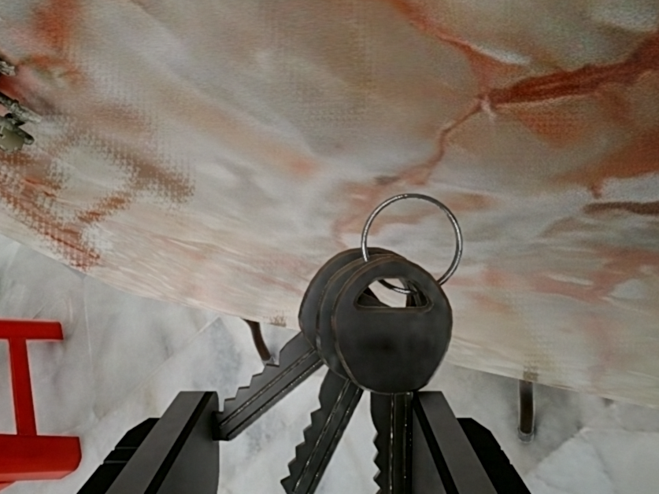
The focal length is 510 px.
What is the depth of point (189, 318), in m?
1.12
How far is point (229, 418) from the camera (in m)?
0.09
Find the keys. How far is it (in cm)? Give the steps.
Location: (386, 349)
Endpoints: (284, 489), (462, 250)
Size in pixels = √((462 - 284)² + (489 - 250)²) = 298 px
Actual size ≈ 5.5 cm
Distance = focal length · actual size / size in pixels = 510 · 5.5 / 298 = 9.4 cm
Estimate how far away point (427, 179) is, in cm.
23.4
